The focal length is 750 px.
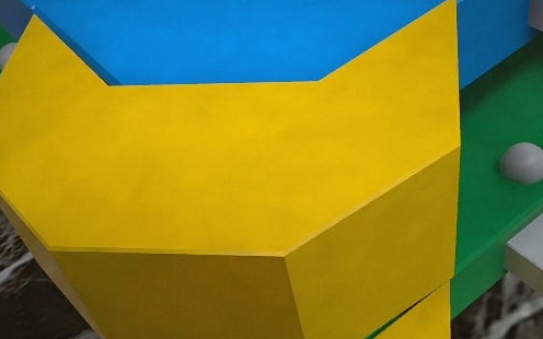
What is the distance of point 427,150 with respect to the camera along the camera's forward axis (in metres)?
0.07

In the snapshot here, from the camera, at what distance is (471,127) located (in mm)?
156

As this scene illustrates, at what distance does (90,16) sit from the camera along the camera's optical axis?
9.9cm

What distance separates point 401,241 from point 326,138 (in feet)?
0.04

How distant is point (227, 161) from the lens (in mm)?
72

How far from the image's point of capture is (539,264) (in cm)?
13.5

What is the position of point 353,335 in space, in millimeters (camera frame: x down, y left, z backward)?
(18, -9, -80)

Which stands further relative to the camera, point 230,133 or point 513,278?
point 513,278

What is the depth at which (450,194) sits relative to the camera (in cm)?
7.4

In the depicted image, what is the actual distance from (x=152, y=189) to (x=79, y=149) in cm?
1.1

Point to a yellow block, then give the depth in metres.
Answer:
[338,193], 0.067 metres

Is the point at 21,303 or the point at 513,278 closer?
the point at 513,278

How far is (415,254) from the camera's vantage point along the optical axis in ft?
0.25

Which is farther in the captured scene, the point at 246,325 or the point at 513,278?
the point at 513,278

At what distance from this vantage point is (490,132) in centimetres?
15.4

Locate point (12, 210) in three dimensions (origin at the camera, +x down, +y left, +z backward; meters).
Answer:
(0.004, 0.026, -0.074)
